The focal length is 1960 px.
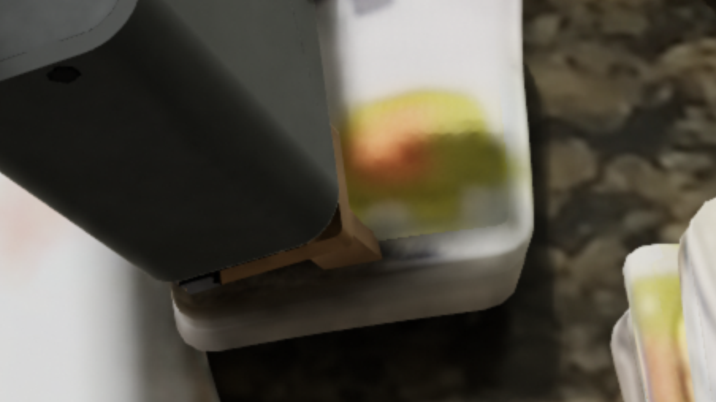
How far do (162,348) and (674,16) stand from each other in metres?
0.171

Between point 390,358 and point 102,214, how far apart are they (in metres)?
0.151

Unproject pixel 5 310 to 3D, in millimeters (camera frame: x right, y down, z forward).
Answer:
(-88, 28, 489)

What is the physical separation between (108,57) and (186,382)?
18.8 centimetres

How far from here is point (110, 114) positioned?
32.2 cm

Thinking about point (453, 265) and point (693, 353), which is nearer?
point (693, 353)

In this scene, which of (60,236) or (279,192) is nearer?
(279,192)

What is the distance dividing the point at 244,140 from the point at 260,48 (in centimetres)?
2.1

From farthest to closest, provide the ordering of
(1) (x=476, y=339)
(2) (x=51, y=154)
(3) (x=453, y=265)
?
(1) (x=476, y=339) → (3) (x=453, y=265) → (2) (x=51, y=154)

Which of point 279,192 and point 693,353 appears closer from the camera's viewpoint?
point 279,192

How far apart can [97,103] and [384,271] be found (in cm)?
14.5

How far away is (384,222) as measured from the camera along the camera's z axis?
1.486 feet

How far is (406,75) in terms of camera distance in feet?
1.551

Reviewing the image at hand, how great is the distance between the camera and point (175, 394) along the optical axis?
48.0 cm

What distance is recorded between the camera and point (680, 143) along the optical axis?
522 millimetres

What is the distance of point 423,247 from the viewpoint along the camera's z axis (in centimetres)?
45.0

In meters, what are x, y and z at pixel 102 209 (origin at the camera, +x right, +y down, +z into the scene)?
(-0.046, 0.002, 0.352)

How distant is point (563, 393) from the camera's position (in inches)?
19.17

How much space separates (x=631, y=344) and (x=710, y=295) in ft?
0.216

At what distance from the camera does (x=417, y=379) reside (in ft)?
1.600

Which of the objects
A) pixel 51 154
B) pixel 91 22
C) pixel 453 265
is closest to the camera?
pixel 91 22

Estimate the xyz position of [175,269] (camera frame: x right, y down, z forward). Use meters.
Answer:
(-0.035, 0.013, 0.379)

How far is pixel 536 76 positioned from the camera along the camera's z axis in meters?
0.530
